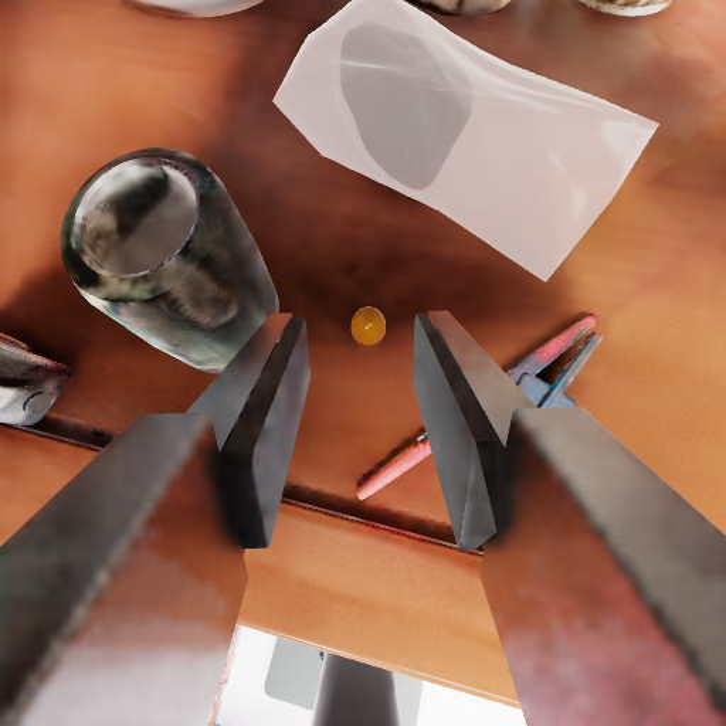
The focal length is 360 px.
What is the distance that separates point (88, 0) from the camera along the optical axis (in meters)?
0.162

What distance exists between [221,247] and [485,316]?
0.083 meters

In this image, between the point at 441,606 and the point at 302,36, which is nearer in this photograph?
the point at 441,606

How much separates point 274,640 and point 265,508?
1.489 metres

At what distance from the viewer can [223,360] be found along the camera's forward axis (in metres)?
0.099

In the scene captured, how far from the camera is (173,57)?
0.152 m

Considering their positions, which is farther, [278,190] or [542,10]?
[542,10]

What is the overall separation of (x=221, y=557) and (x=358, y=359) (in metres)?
0.082

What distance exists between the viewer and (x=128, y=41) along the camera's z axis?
0.507ft

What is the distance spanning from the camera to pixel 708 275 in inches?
4.82

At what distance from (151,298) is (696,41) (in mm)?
238

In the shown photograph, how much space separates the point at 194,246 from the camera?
6.7 centimetres

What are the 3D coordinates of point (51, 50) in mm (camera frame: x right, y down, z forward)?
(-132, -132, 153)

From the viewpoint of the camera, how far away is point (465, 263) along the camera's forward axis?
124 millimetres

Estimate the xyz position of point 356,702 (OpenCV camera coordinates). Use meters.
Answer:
(-0.012, 0.627, 0.668)

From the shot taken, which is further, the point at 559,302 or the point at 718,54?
the point at 718,54

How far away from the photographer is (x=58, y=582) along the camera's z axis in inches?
0.75
